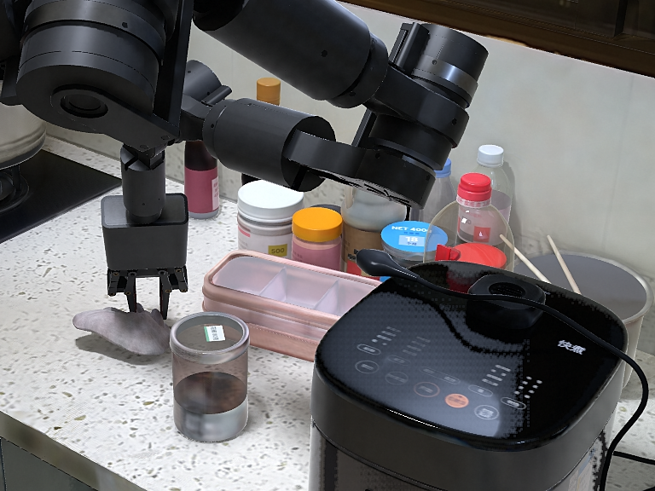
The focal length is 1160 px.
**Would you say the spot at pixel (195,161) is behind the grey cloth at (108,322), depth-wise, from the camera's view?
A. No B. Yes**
B.

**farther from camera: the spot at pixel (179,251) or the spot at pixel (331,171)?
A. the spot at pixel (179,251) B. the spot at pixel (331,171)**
A.

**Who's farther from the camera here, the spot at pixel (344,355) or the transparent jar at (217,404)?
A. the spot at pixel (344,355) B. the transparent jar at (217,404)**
B.

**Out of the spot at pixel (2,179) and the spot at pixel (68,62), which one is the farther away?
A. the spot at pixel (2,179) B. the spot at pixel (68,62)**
A.

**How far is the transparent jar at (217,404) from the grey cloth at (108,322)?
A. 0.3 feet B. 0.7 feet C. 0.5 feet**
B.

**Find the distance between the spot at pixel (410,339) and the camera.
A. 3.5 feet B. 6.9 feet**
A.

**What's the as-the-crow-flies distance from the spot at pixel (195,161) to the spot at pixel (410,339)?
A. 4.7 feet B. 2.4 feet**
B.

